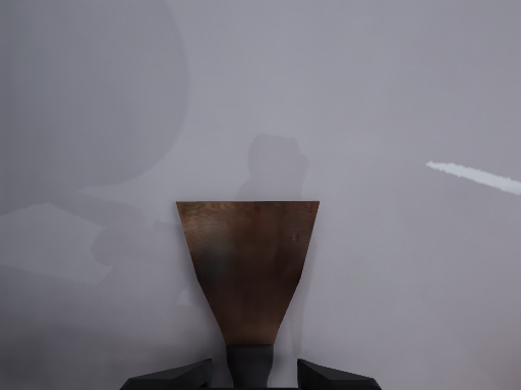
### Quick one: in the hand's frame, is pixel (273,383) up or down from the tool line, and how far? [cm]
Down: 1.5 centimetres

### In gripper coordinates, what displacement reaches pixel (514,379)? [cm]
Right: 17.2 centimetres / down: 1.2 centimetres / forward: 1.1 centimetres

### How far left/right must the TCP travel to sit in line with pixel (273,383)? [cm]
Right: 1.2 centimetres

